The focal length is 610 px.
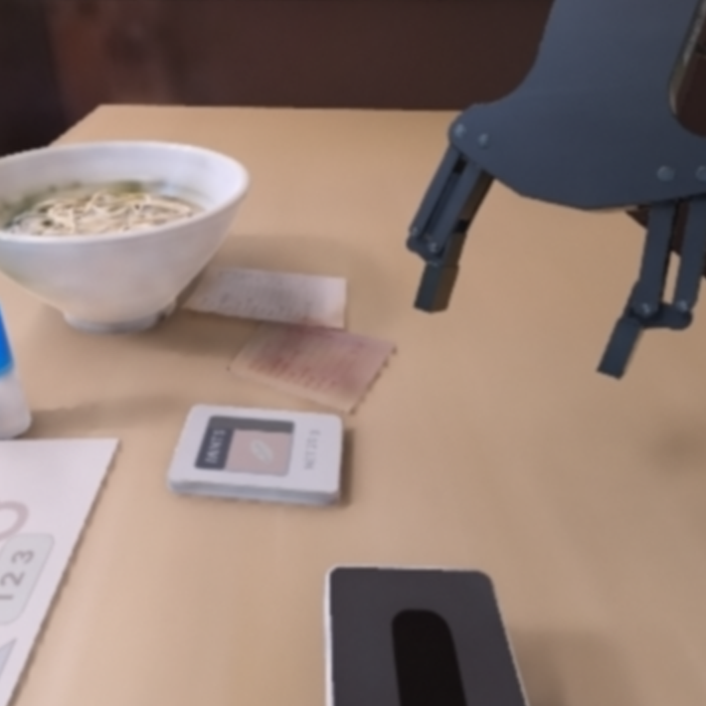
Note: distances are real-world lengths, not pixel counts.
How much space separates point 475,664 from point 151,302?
0.30 meters

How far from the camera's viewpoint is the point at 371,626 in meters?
0.20

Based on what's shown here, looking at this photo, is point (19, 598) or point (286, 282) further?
point (286, 282)

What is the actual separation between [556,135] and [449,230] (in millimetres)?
49

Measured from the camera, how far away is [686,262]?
8.19 inches

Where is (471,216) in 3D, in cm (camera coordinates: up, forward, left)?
(5.6, 25.5, -4.6)

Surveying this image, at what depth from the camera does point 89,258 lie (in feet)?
1.08

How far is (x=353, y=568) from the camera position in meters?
0.22

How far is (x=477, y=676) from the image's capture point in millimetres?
192

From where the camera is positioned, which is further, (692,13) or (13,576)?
(13,576)

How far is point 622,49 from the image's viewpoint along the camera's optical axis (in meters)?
0.21

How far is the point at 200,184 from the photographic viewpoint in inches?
18.56

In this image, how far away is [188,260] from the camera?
1.238 feet

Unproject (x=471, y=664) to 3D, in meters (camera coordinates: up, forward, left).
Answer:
(-0.096, 0.195, -0.035)

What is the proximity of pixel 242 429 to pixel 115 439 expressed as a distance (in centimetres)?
7.2

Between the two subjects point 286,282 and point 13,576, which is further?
point 286,282

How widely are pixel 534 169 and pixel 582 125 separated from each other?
0.02 m
